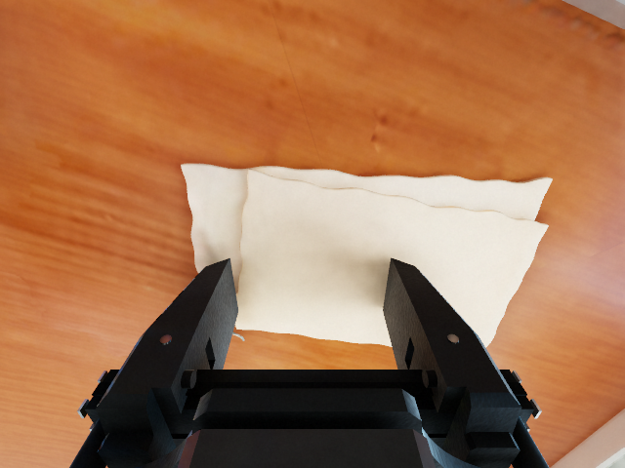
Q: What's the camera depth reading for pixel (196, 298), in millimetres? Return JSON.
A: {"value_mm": 86}
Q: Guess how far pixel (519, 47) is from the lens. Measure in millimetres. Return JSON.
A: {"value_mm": 82}
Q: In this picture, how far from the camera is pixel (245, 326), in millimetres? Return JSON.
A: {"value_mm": 125}
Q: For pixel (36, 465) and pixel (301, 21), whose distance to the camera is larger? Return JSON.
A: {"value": "pixel (36, 465)"}
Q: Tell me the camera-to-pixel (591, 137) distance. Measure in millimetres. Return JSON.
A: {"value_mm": 93}
